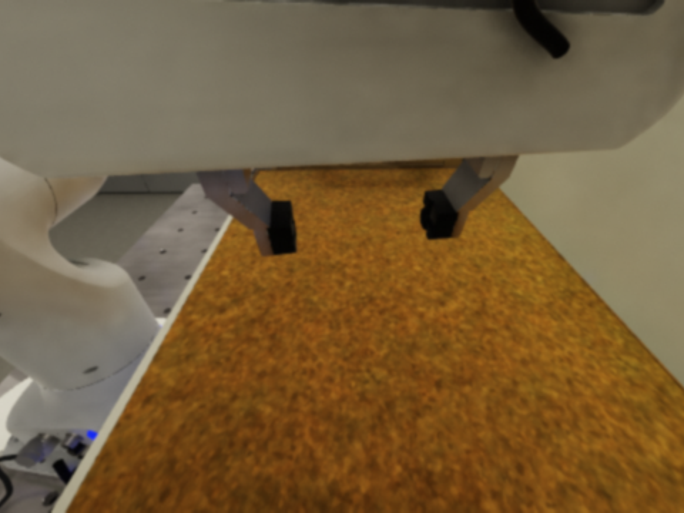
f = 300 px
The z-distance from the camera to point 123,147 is 8 centimeters.
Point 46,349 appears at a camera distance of 28 centimeters.
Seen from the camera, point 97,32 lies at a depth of 6 centimeters.
